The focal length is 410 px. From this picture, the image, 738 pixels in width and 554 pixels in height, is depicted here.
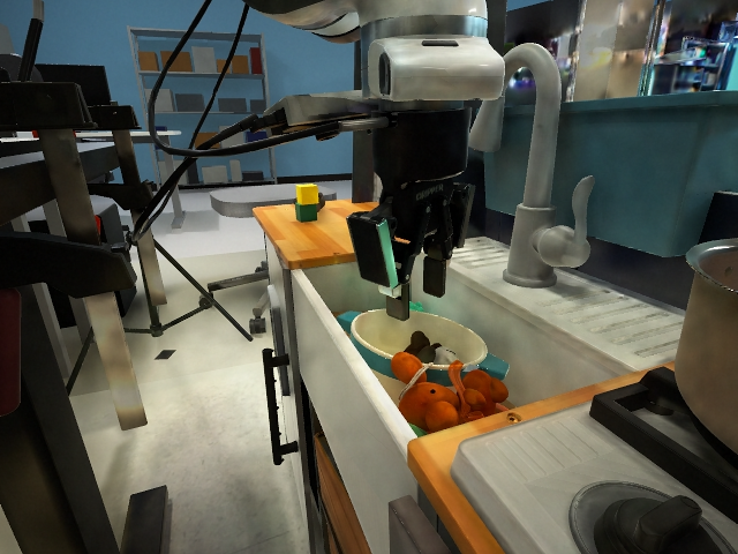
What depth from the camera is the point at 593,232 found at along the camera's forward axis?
1.215ft

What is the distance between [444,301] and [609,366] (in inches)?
8.62

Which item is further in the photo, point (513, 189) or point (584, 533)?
point (513, 189)

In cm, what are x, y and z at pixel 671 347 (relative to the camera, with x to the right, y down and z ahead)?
(21.3, 5.0, 28.9)

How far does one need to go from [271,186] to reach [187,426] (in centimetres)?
114.6

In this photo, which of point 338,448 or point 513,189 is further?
point 513,189

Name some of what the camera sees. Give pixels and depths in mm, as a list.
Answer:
- tap lever (578, 207): 339 mm
- tap spout (531, 53): 358 mm

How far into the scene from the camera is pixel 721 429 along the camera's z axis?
143mm

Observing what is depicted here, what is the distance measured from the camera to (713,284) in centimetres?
14.6

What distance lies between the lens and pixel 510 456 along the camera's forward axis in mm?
176

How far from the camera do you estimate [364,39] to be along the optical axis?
10.81 inches

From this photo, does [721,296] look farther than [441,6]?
No

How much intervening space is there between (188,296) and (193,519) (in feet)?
4.191

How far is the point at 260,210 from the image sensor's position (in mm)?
801

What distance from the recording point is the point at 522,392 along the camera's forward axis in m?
0.372

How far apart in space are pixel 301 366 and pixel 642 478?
0.420m

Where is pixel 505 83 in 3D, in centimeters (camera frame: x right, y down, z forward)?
(13.6, -19.3, 40.9)

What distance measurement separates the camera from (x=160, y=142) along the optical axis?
0.276m
